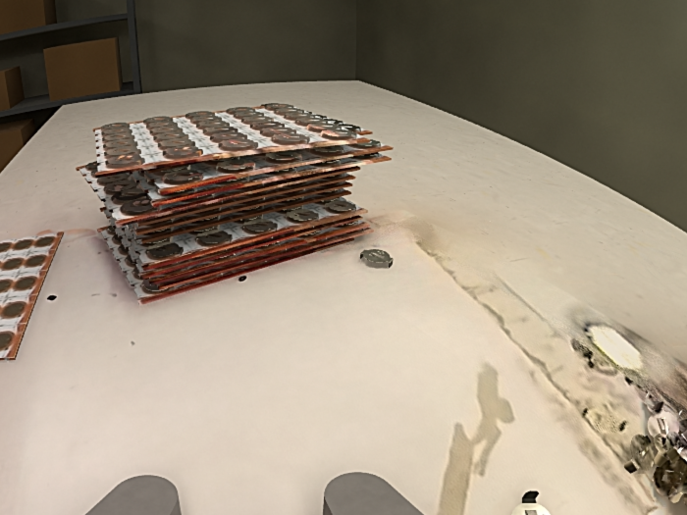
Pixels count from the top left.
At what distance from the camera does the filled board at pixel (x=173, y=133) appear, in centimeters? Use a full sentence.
The range from the camera to the filled board at pixel (x=173, y=133) is 26.1 centimeters.
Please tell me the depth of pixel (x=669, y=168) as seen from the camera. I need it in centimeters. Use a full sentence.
Pixel (x=669, y=168) appears at a camera distance of 120.6 centimeters.
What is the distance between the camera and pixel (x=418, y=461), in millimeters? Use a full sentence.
Relative to the camera, pixel (x=418, y=461) sits at a depth of 170 millimeters.
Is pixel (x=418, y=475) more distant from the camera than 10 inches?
No
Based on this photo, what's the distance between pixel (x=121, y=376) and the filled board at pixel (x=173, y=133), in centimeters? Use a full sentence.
In the real scene, pixel (x=121, y=376) and the filled board at pixel (x=173, y=133) are separated by 14.6 centimeters, point to point.
